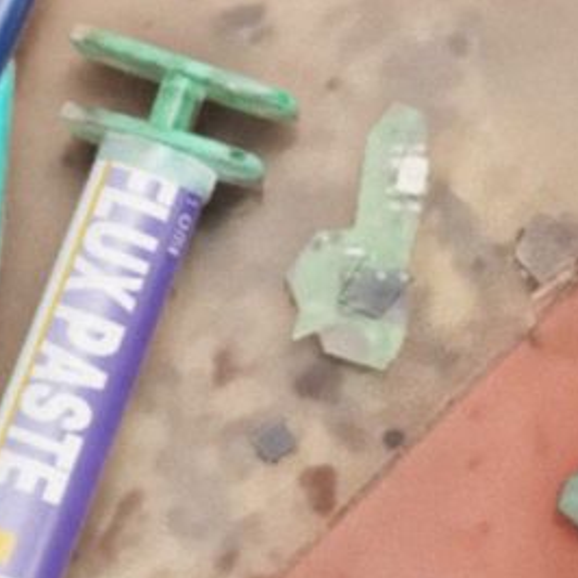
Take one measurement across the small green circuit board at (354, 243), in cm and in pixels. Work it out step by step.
True span ≈ 3.7 cm
Edge pixels: (338, 358), (372, 128)
Apparent span = √((372 - 338)² + (358 - 128)²) = 232 px
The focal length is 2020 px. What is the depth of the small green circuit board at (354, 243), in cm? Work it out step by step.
Distance from the camera = focal length · true span / apparent span = 2020 · 3.7 / 232 = 32.2 cm
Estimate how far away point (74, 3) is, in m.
0.337
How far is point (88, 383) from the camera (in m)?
0.302
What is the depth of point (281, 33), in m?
0.334
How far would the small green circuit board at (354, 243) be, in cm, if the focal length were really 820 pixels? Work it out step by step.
Distance from the camera = focal length · true span / apparent span = 820 · 3.7 / 232 = 13.1 cm
